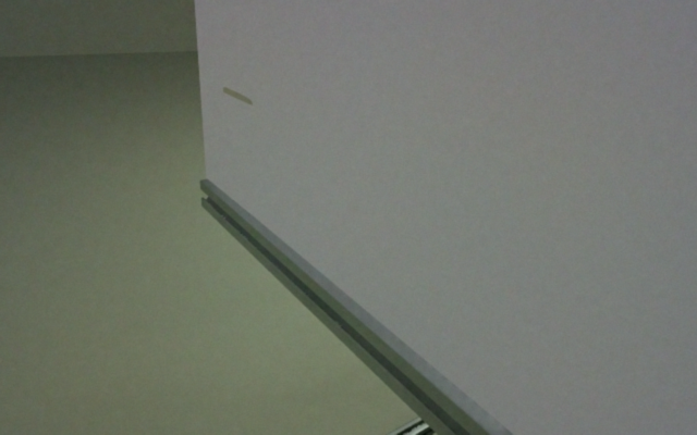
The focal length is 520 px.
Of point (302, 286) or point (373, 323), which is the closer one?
point (373, 323)

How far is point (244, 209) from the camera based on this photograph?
474mm

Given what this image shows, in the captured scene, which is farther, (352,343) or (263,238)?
(263,238)

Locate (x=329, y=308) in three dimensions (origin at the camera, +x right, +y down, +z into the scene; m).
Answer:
(-0.014, 0.066, 0.375)

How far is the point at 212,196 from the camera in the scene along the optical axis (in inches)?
20.10

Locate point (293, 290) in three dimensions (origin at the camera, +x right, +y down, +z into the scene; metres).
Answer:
(-0.043, 0.057, 0.403)

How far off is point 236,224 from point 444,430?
285mm

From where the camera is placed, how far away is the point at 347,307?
0.343 meters

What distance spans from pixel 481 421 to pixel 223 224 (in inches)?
12.62

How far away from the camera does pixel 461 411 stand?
0.874 ft

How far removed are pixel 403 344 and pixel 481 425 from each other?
69mm

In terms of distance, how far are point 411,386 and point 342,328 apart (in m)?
0.065

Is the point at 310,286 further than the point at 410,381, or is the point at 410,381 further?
the point at 310,286

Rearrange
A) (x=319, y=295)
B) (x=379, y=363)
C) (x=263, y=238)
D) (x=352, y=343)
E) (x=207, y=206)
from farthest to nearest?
(x=207, y=206) → (x=263, y=238) → (x=319, y=295) → (x=352, y=343) → (x=379, y=363)

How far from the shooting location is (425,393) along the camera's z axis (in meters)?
0.289

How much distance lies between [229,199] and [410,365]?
26.7cm

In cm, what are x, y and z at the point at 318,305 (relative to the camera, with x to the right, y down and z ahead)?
(-2.2, 6.4, 37.7)

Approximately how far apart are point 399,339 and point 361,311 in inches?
1.40

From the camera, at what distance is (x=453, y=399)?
10.70 inches

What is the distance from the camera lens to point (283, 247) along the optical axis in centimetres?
41.3

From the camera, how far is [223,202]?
48.9cm

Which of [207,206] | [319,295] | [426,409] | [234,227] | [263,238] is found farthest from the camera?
[207,206]

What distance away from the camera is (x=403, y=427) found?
0.977 meters
